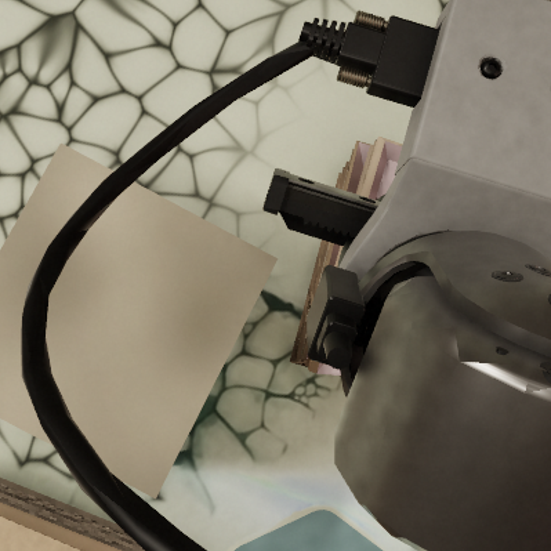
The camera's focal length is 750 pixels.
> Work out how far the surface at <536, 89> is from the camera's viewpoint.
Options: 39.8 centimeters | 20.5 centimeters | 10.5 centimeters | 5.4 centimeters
20.5 centimeters
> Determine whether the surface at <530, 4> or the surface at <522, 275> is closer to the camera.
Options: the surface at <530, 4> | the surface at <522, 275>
the surface at <522, 275>
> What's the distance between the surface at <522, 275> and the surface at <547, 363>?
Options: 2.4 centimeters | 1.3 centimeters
2.4 centimeters
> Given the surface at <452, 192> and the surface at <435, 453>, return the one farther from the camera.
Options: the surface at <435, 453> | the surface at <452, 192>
the surface at <452, 192>
